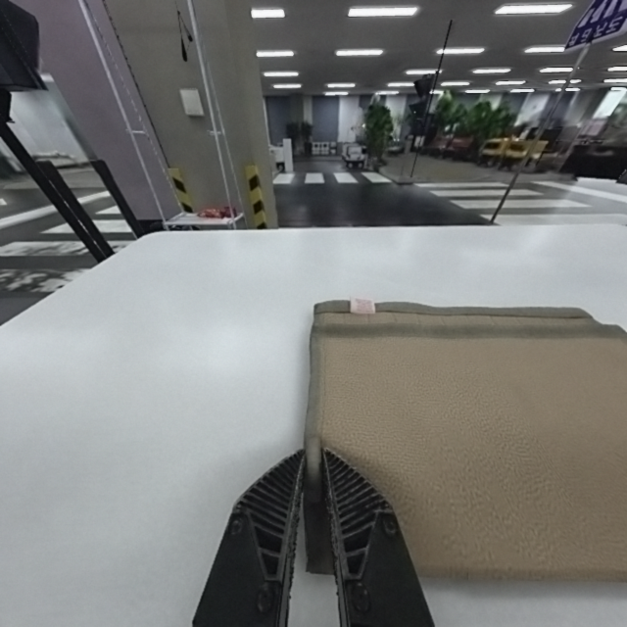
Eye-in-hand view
(1) Is the surface at (x=103, y=454) or is the black bar at pixel (x=106, y=180) the farther one from the camera? Tell me briefly.
Solution: The black bar at pixel (x=106, y=180), I'd say.
(2) How far into the scene is the surface at (x=432, y=612), counting from the camera? Answer in a sentence.
Solution: The camera is 102mm from the surface at (x=432, y=612).
(3) From the camera's point of view, is the surface at (x=406, y=291) or the rack at pixel (x=195, y=220) farther away? Tell me briefly.
Solution: The rack at pixel (x=195, y=220), by depth.
(4) What's the distance from my viewpoint to the surface at (x=109, y=555)? Tell me briefly.
Solution: 116mm, roughly.
(5) What's the camera depth reading for the surface at (x=512, y=437)? Answer in a sentence.
Solution: It's about 144mm away.
(6) Tell me the distance from the camera to the surface at (x=331, y=446). Tell me briefly.
Solution: Around 137mm.
